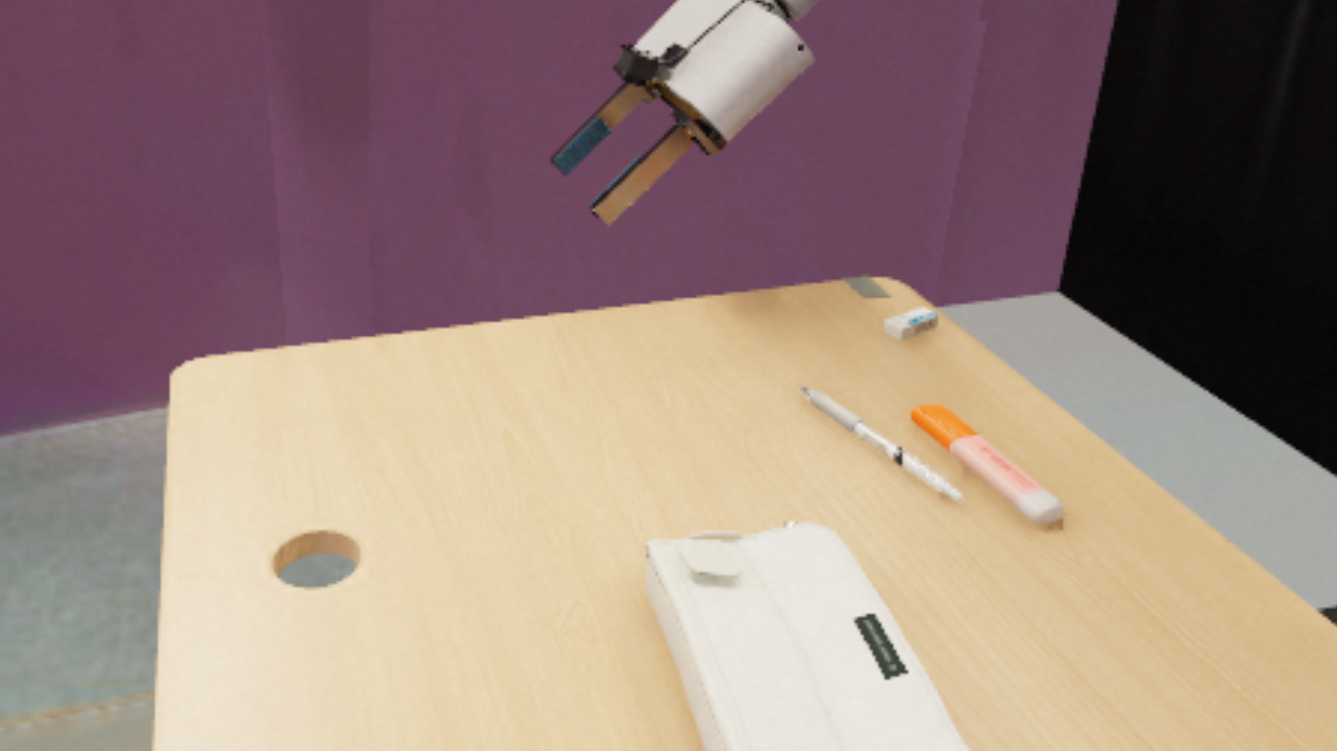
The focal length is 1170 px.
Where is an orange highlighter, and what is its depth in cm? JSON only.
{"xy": [1019, 487], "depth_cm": 69.5}
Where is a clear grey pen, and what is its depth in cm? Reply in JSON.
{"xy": [850, 418], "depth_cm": 77.0}
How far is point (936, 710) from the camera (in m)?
0.50
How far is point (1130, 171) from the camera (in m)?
2.15
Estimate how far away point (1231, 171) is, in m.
1.95
